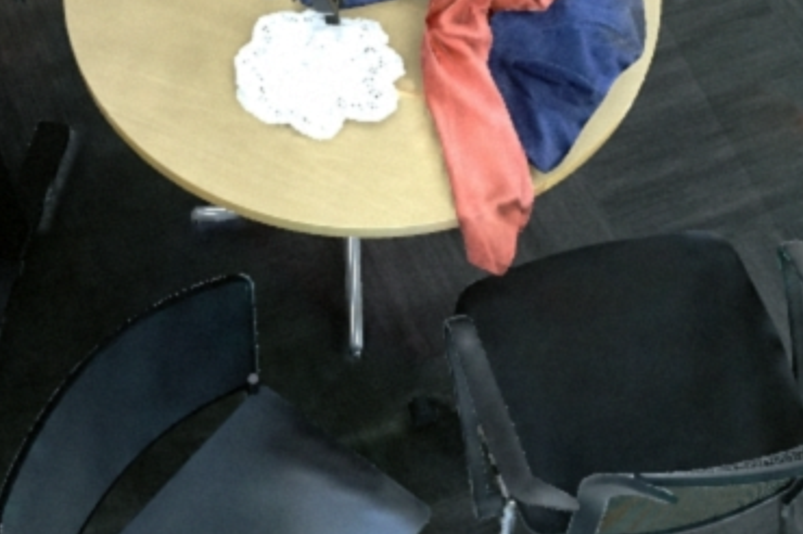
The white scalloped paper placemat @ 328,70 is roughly 24 cm across.
